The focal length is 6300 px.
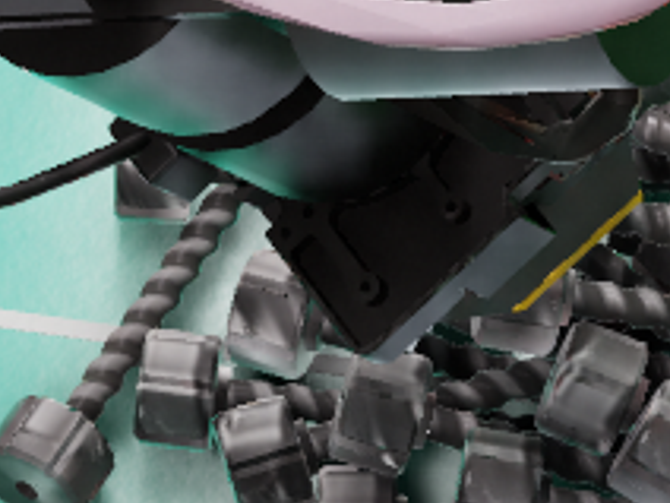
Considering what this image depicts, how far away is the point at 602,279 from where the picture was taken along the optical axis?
1.34 m

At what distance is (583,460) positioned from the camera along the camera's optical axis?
1.32 meters

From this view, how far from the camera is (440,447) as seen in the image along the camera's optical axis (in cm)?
136.2

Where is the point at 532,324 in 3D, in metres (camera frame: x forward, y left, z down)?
(1.310, -0.041, 0.015)

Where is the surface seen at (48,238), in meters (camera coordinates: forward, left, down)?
(1.395, 0.063, -0.003)

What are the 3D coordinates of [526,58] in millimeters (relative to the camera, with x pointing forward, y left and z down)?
(1086, -33, -33)

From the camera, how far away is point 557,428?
131.5cm

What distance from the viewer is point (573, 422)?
131.2 centimetres

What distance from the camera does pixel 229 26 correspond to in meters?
1.12

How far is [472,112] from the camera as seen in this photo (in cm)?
112.3

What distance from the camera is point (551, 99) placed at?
1.19m

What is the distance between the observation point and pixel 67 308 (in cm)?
138.5

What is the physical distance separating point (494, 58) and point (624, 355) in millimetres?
233

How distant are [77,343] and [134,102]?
0.26 metres
